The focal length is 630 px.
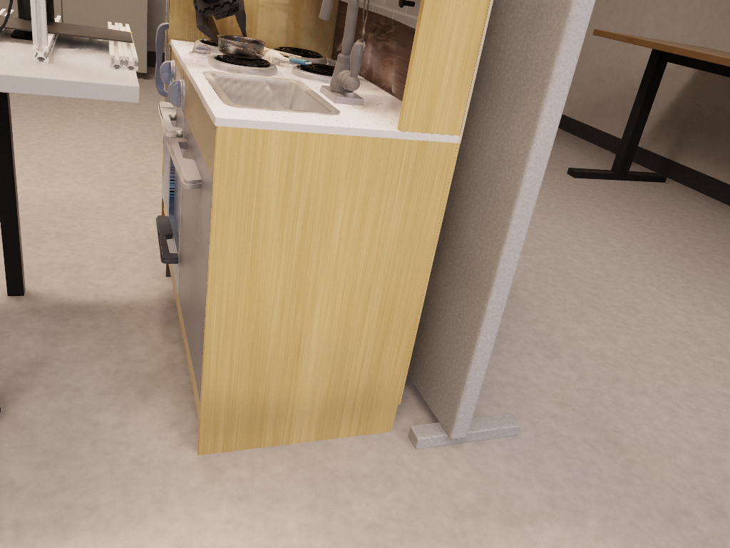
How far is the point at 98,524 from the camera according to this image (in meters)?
0.962

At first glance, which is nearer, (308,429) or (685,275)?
(308,429)

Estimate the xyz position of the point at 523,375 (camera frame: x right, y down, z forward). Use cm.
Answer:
(38.6, 24.7, 153.4)

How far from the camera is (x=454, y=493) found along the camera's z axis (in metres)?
1.143

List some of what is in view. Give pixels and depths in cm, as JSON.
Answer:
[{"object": "stainless steel pan", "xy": [254, 51], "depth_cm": 118.6}]

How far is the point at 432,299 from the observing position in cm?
127.9

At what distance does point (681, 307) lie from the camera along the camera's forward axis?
2055 millimetres

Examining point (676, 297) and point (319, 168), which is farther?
point (676, 297)

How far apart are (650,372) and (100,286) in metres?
1.433

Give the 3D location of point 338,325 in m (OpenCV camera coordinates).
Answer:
(-0.045, 0.089, 1.098)

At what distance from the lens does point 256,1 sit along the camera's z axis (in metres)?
1.447

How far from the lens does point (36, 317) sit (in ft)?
4.675

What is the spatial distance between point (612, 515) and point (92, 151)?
2.239 m

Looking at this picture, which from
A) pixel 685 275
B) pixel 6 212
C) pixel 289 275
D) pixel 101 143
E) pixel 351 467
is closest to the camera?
pixel 289 275

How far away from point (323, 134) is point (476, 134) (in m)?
0.324

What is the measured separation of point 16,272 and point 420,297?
3.172 ft

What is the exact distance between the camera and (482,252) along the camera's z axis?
1106 mm

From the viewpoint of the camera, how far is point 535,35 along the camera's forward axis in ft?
3.152
